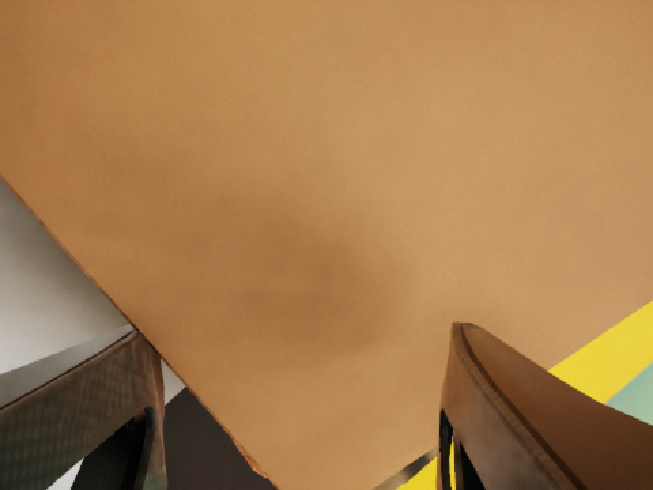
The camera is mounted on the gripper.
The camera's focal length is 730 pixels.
Tell me how far into the scene point [614, 268] sits, measured from the camera. [cm]
Answer: Point [614, 268] is at a depth of 11.5 cm.
So how far away from us is point [306, 31] in this picture, in cm?
Answer: Point [306, 31] appears at a camera distance of 8.2 cm.
Can you tell if point [406, 146] is more than 5 cm away from the camera? (yes/no)
Answer: Yes
Compute the depth of point [441, 206] in camera coordinates. [cm]
Answer: Point [441, 206] lies at roughly 9.9 cm from the camera.
How far does point [497, 213] lie from the point of view of this shot, in cm?
Answer: In camera coordinates, point [497, 213] has a depth of 10.2 cm.
Distance of point [18, 245] from the lens, in cm?
Answer: Point [18, 245] lies at roughly 13.1 cm from the camera.
